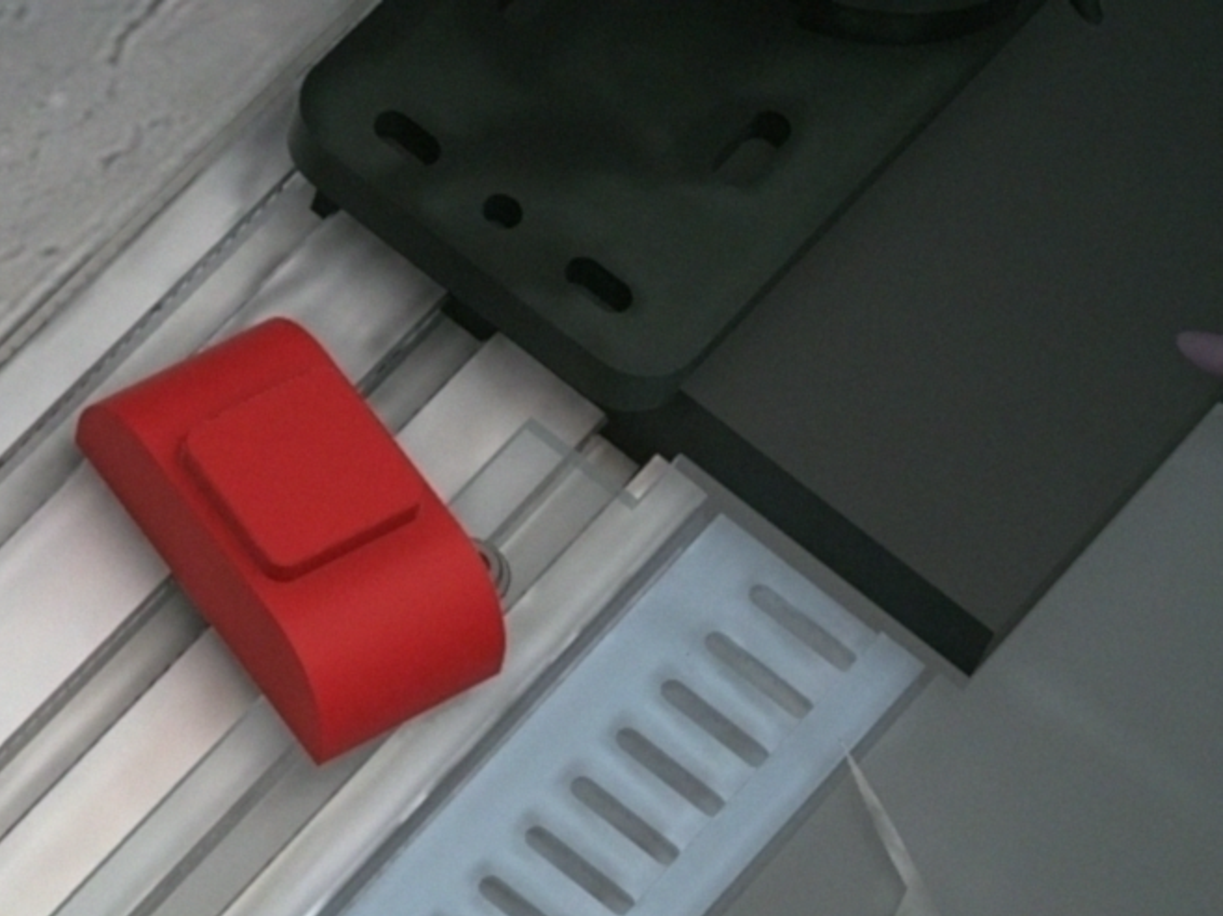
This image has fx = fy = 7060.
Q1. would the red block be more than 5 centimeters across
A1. No.

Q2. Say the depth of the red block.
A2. About 99.4 centimeters.

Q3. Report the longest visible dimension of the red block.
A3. About 6.2 centimeters.

